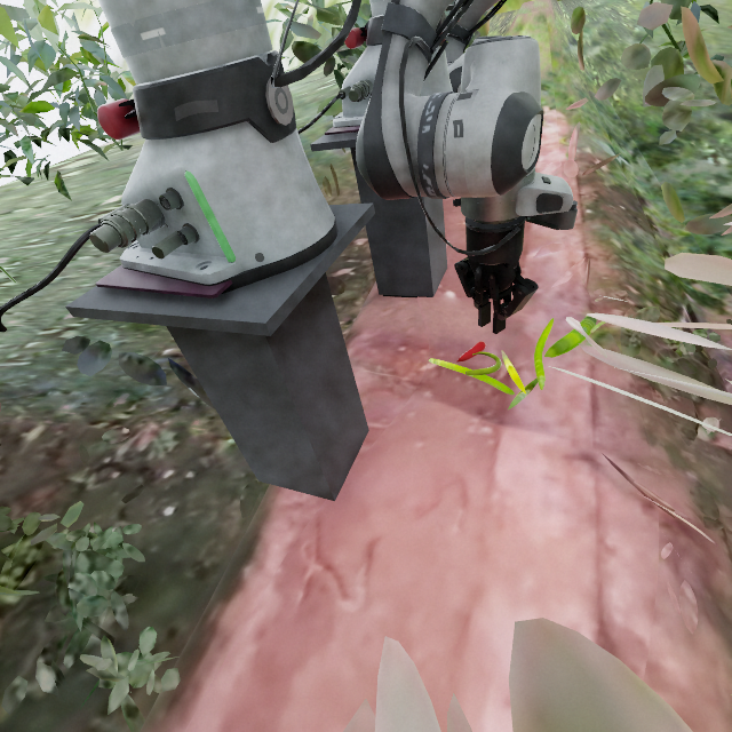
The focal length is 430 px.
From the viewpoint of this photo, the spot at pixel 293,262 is 38cm away.
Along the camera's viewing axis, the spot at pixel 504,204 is 50cm out.
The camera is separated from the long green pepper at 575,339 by 72cm.
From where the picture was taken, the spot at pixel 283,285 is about 36cm away.
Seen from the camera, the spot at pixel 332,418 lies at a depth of 55cm.
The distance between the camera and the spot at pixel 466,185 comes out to 42cm.
